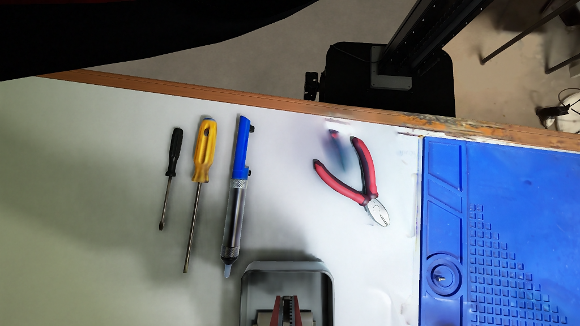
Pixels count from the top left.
Check: the black handled small screwdriver at (174, 144) lies to the left of the end effector? Answer: yes
how far do I still have to push forward to be even with the yellow screwdriver at (200, 164)
Reply in plain English. Answer: The along-axis distance from the fingertips to the yellow screwdriver at (200, 164) works out to 17 mm.
In the wrist camera's image, what's the vertical gap between the black handled small screwdriver at (174, 144) and the gripper's pointing direction? Reply in plain English. Answer: In the gripper's frame, the black handled small screwdriver at (174, 144) sits relative to its pointing line, up or down, at 162 mm up.
right shift needed to reach the yellow screwdriver at (200, 164)? Answer: no
In this wrist-cam shot, is the red pliers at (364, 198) on the left or the right side of the fingers? Reply in plain English. Answer: In the photo, the red pliers are found to the right of the gripper.
How far ahead, along the approach direction, is the red pliers from the gripper fingers? Reply in plain English. Answer: Moving straight along its axis, the tool tip reaches the level of the red pliers after 24 mm.
How far does the hand have to reach forward to get level with the black handled small screwdriver at (174, 144)? Reply in plain English. Answer: Counting only the direction the gripper points, the black handled small screwdriver at (174, 144) is ahead of the jaw tips by 25 mm.
